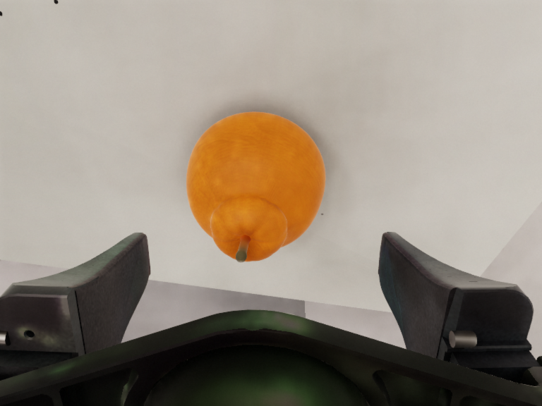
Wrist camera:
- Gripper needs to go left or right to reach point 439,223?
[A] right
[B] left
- [A]
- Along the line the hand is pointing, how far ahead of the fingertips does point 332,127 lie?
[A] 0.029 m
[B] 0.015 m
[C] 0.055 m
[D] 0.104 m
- [D]
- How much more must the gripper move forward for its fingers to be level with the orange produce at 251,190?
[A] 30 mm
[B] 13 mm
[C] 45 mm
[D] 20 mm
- [C]
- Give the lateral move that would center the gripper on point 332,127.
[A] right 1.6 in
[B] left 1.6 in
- [A]
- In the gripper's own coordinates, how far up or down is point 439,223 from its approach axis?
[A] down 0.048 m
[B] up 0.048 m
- [A]
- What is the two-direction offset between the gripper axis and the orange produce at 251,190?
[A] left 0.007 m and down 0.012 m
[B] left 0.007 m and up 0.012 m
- [B]
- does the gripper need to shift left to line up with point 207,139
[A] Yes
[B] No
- [A]
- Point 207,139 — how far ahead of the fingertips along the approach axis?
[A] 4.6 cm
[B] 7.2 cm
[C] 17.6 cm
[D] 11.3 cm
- [B]
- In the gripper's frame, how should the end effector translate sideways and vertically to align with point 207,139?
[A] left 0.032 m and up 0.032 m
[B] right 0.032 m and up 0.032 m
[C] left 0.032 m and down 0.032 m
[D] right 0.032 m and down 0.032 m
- [A]
